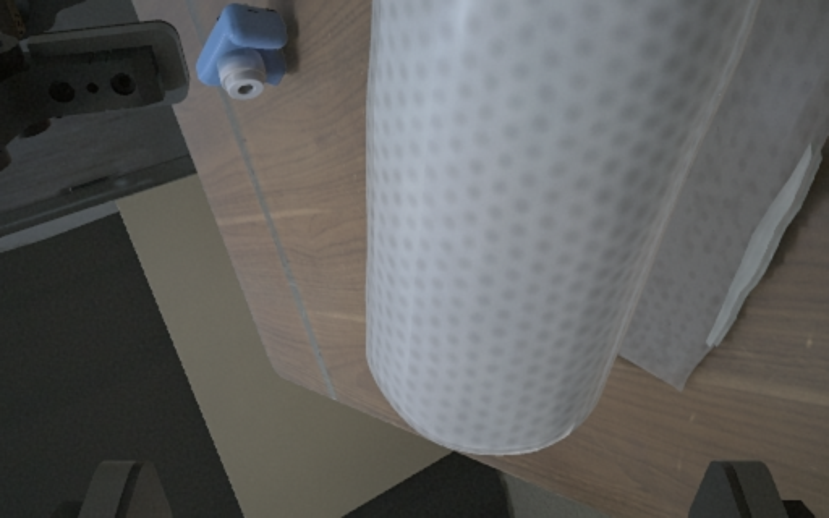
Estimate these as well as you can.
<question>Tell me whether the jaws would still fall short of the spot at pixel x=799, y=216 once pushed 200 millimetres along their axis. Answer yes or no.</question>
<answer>No.</answer>
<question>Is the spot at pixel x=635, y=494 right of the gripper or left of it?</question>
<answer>right</answer>
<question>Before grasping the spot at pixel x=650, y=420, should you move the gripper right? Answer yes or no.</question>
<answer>Yes.</answer>
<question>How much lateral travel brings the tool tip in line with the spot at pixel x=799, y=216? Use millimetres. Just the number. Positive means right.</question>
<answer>+141</answer>
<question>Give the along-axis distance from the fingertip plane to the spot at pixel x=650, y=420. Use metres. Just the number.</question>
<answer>0.178</answer>
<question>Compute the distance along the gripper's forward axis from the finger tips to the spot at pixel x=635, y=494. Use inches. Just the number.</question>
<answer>6.8</answer>
